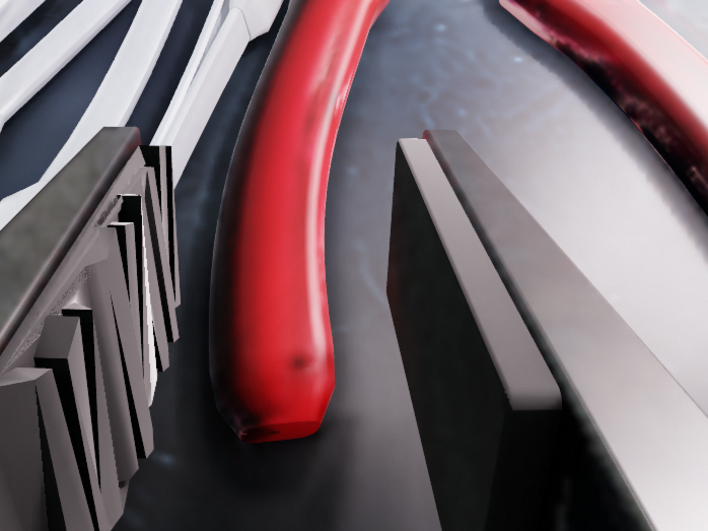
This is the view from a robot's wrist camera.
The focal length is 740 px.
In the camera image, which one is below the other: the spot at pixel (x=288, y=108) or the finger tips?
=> The finger tips
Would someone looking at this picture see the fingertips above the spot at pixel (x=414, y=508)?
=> Yes
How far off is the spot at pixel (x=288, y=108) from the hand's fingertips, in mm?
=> About 36 mm
